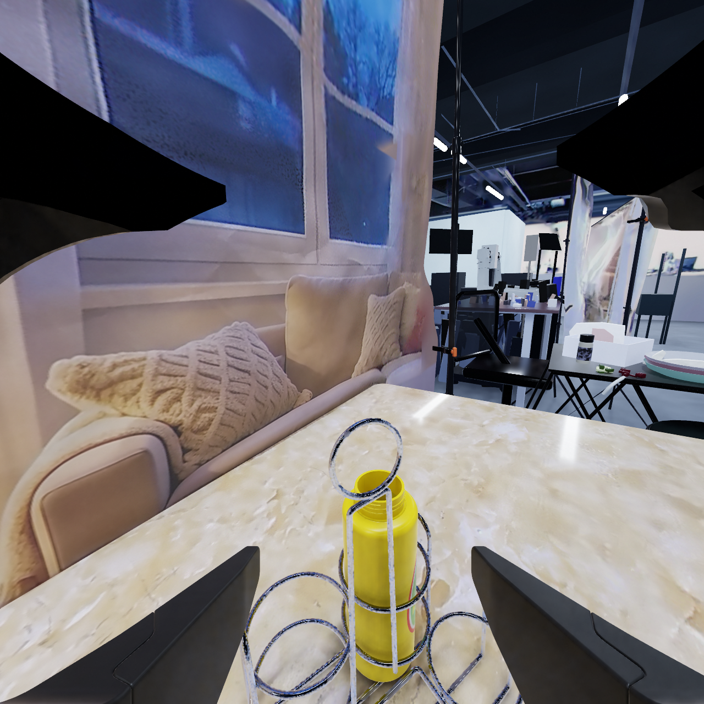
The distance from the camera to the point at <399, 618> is 18.0 centimetres.
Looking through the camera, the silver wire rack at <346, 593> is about 17.8 centimetres away.
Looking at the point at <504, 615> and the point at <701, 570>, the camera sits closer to the point at <504, 615>.
